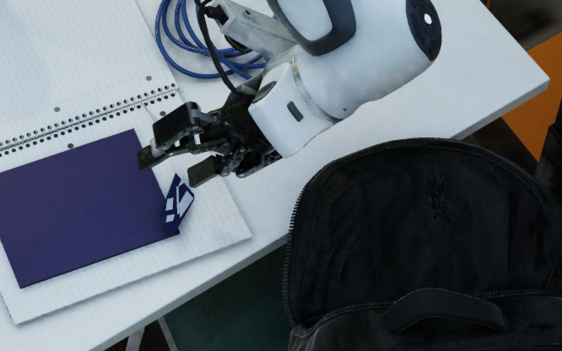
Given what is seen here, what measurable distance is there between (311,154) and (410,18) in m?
0.352

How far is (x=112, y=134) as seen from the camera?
8.601 feet

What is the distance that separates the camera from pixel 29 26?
8.841ft

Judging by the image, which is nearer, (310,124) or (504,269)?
(310,124)

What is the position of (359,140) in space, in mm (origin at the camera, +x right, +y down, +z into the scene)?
(85, -38, 2643)

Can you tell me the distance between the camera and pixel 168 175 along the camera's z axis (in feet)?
8.523

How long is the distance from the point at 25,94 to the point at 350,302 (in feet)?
1.418

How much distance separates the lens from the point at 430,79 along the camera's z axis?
2.689 meters

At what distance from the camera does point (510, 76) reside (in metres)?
2.697

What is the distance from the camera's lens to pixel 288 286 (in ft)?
8.251

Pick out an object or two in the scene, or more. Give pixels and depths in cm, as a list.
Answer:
- thin purple notebook [92, 201]: 257.2 cm

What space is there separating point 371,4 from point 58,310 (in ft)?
1.578

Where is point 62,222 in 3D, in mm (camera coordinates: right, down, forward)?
(-230, 49, 2556)

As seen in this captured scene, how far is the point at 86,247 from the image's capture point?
2.542 m

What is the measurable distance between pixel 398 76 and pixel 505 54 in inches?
15.98

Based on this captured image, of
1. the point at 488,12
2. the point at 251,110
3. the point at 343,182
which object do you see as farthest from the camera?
the point at 488,12

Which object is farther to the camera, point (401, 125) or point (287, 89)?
point (401, 125)

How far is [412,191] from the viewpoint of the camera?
2.565 meters
